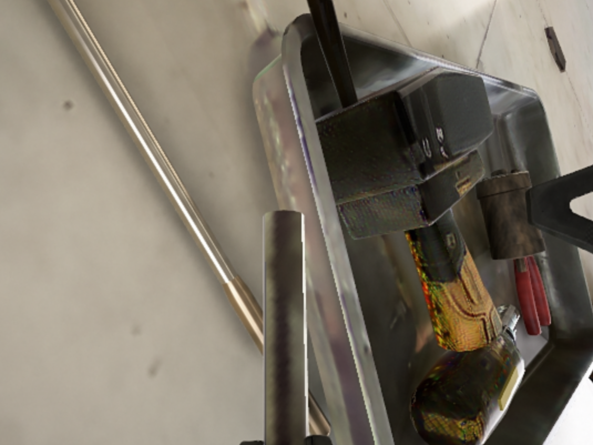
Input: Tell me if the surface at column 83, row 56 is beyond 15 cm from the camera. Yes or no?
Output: Yes.
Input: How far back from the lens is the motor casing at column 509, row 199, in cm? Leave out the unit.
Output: 46.8
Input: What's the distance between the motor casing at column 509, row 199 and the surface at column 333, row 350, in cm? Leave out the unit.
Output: 29.9
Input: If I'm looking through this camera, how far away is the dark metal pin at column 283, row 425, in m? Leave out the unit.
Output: 0.091
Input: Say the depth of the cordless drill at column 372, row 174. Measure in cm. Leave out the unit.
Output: 26.5
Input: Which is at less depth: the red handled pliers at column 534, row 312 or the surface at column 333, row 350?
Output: surface at column 333, row 350
